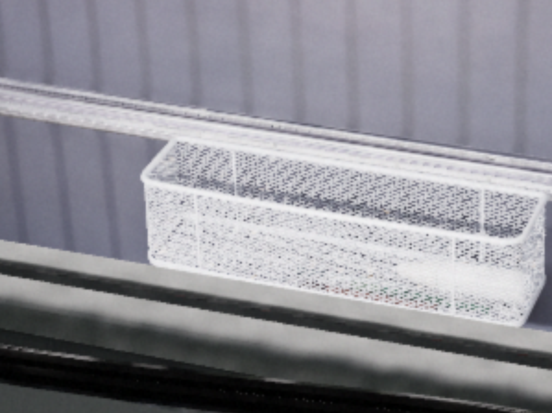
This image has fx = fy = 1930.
**Find the depth of point (213, 21). Measure in m.**
1.9 m

**Tell me the distance from the viewpoint to the white mesh basket located at (434, 233). Measure in m.**
1.8 m

**Work out how far point (194, 98) is from the camera's viewpoint. Measure in m.**
2.0 m

